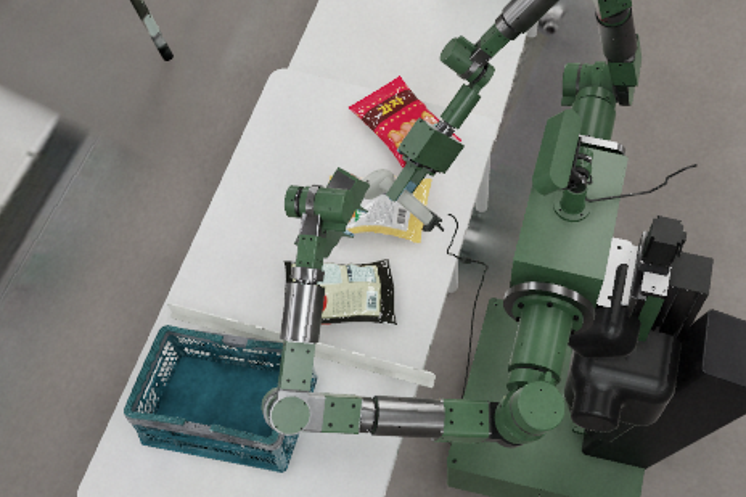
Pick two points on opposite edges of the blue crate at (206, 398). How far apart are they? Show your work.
Real size ≈ 25.9 cm
Edge pixels: (204, 458), (228, 334)
Size in pixels = √((228 - 204)² + (458 - 334)²) = 126 px
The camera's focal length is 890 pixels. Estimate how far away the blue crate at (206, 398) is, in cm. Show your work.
Distance = focal length · real size / size in pixels = 890 · 25.9 / 126 = 182.9 cm
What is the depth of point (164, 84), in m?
3.184
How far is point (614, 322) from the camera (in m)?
1.725
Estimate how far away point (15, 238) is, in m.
2.865
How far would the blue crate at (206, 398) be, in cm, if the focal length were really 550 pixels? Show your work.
Distance = focal length · real size / size in pixels = 550 · 25.9 / 126 = 113.1 cm
